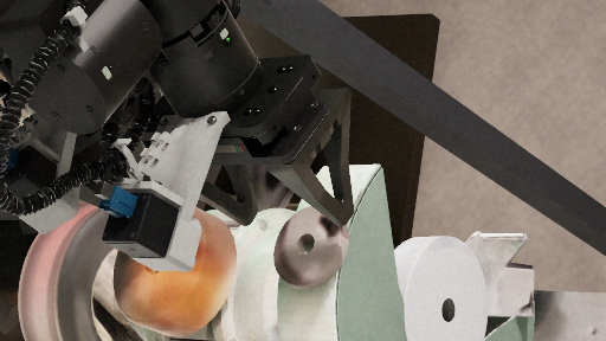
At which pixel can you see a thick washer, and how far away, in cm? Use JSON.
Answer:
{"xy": [320, 271], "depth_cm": 89.0}

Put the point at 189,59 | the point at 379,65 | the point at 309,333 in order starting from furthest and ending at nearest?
the point at 379,65
the point at 309,333
the point at 189,59

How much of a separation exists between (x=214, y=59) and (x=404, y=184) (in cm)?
198.6

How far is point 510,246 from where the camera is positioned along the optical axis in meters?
1.07

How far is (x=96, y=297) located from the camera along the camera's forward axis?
1.15 meters

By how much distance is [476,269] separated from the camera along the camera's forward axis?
100.9cm

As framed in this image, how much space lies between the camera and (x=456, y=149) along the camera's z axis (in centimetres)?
184.9

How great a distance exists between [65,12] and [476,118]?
1157mm

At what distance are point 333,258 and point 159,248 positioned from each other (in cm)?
13.9

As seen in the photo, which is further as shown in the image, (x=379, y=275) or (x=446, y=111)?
(x=446, y=111)

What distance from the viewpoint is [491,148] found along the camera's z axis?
186.0cm

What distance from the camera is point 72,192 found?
0.91m

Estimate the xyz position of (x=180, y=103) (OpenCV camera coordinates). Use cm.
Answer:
(-6.9, -3.8, 82.3)

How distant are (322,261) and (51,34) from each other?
10.10 inches

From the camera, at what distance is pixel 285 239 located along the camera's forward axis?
0.92 meters

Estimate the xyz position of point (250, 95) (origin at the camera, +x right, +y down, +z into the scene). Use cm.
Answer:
(-3.0, -4.3, 82.4)

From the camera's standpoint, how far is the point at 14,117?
2.271 ft

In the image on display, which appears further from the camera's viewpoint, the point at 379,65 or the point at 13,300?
the point at 13,300
